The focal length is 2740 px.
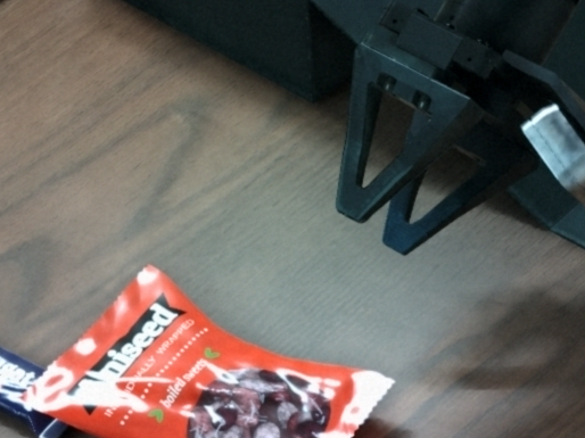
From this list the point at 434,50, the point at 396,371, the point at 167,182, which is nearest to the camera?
the point at 434,50

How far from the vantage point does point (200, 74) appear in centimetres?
155.3

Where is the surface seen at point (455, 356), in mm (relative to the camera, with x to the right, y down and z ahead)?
(83, 70, 1386)

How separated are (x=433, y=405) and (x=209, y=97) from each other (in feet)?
0.870

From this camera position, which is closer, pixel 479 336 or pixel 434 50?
pixel 434 50

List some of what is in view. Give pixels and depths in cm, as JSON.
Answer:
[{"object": "red candy bag", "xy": [254, 416], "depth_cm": 133.6}]

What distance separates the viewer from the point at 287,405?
1.342 meters

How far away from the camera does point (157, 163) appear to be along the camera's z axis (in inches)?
59.18

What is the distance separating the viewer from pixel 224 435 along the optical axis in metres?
1.330

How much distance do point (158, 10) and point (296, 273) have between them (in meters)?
0.228

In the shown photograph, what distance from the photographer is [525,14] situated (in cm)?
131.4

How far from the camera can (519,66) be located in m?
1.299

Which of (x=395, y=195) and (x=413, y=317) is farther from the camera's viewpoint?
(x=413, y=317)

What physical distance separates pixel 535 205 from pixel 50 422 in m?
0.284

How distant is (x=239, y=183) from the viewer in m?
1.487

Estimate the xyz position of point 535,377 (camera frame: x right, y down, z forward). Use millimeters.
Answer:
(122, 79, 1373)

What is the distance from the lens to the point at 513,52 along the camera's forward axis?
4.316 feet

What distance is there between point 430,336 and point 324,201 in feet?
0.378
